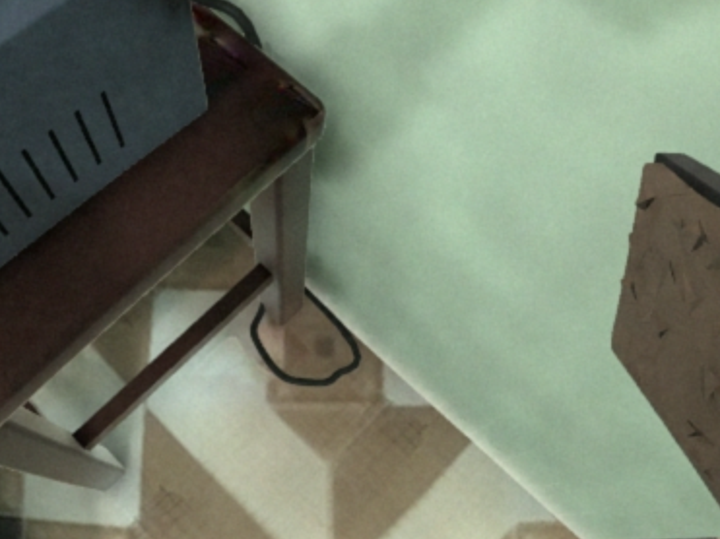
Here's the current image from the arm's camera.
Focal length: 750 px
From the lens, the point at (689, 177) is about seven centimetres away.
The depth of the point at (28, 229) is forty centimetres.
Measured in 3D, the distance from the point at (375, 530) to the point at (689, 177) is eighty centimetres.
